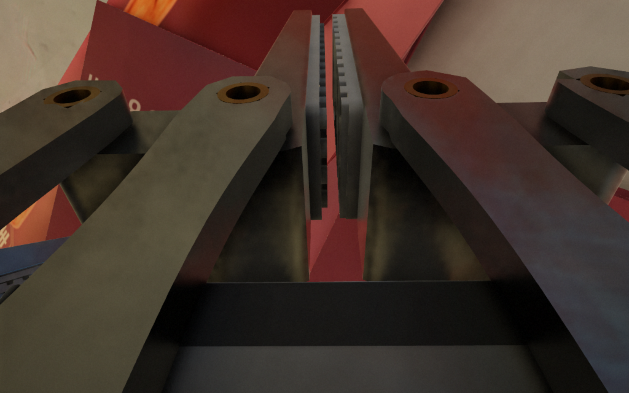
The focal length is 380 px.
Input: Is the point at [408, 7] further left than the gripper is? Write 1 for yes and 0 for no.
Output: 0
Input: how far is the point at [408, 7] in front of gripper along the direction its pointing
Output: 58 millimeters.
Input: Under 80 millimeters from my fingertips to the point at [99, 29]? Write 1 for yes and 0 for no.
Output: 0
